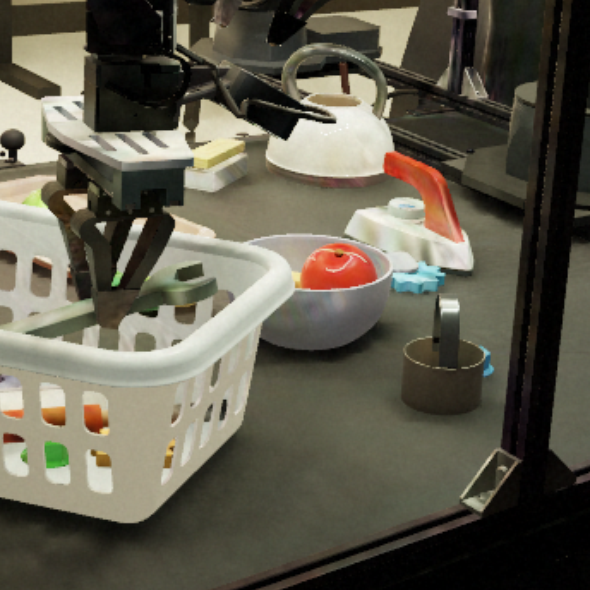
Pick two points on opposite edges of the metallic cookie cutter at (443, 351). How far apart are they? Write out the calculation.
Actual span ≈ 8.0 cm
Edges: (439, 414), (448, 293)
Apparent span = sqrt((448 - 439)^2 + (414 - 293)^2) = 121 px
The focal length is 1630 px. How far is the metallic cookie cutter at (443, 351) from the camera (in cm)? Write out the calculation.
Distance from the camera = focal length * actual span / apparent span = 1630 * 8.0 / 121 = 107.8 cm
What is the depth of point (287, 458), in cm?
99.8
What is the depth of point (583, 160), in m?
1.47
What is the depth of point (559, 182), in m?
0.87
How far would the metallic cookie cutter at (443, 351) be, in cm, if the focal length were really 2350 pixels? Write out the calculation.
Distance from the camera = focal length * actual span / apparent span = 2350 * 8.0 / 121 = 155.4 cm
